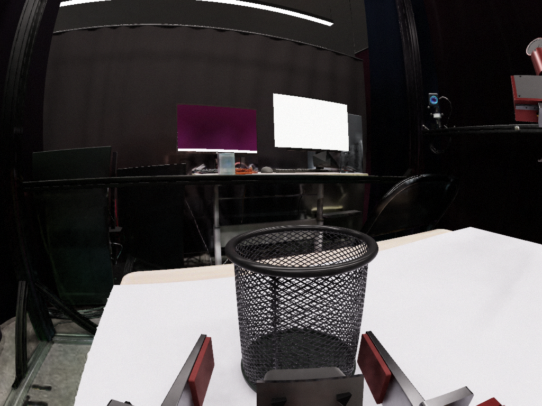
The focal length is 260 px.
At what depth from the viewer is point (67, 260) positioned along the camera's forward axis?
41.02 inches

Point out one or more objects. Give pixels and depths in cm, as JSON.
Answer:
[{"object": "black mesh cup", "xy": [301, 352], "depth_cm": 17.8}]

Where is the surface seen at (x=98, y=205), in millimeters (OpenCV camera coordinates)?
(-840, 14, 1077)

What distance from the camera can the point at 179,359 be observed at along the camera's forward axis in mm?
169

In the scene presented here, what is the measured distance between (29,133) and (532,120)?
5.731 ft

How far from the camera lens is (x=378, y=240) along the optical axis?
1.522 metres

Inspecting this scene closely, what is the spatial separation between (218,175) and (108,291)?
88.1cm

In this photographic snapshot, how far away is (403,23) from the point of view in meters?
1.241

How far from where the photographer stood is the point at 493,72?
92.1 cm

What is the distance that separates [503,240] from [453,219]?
43.24 inches

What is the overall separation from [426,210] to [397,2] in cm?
148.7

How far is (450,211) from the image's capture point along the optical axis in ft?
4.456

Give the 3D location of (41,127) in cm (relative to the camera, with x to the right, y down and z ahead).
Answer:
(-118.4, -38.9, 93.9)

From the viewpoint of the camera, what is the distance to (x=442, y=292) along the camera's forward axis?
25.9 cm

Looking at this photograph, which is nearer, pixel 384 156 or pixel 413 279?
pixel 413 279

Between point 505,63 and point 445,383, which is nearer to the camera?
point 445,383

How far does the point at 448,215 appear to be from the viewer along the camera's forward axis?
1.372 metres

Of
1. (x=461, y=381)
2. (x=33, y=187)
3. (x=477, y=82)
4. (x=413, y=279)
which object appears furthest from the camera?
(x=477, y=82)
